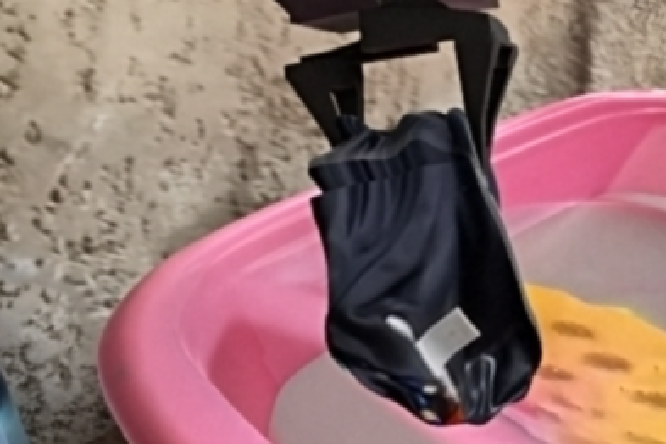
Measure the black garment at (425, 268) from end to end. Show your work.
True size ≈ 15.7 cm
Endpoints: (408, 113), (443, 426)
Size in pixels = √((443 − 408)² + (426 − 113)²) = 315 px
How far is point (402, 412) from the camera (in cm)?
48.3
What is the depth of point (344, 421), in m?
0.474
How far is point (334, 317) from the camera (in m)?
0.312
